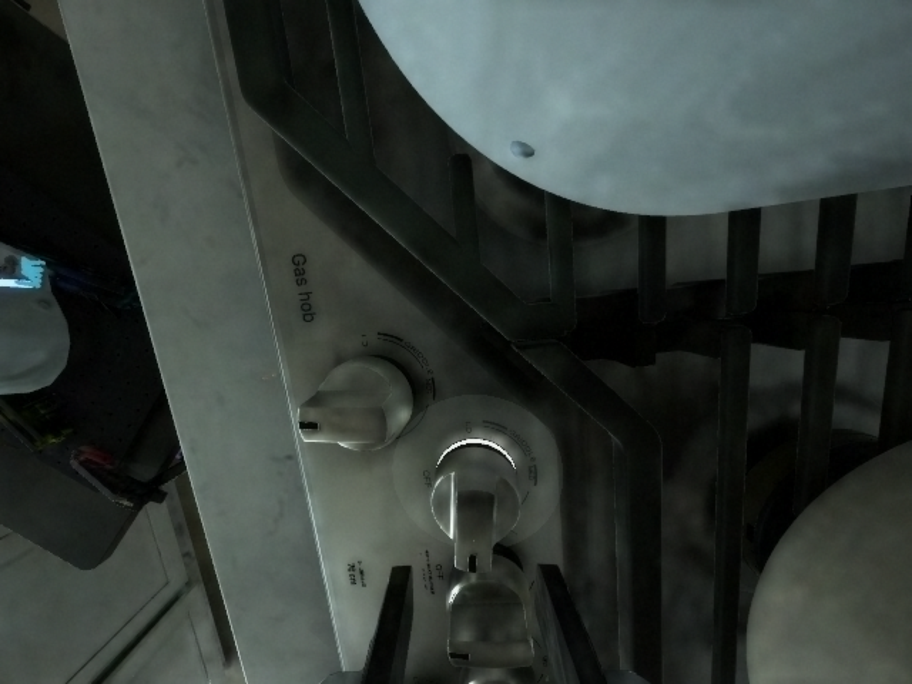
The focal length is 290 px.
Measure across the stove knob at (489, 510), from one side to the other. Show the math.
Real size ≈ 4.1 cm
Edges: (432, 510), (521, 510)
Size in pixels = 521 − 432 = 89 px
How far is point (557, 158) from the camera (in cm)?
6.4
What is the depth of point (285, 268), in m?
0.145
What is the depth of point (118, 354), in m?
0.349
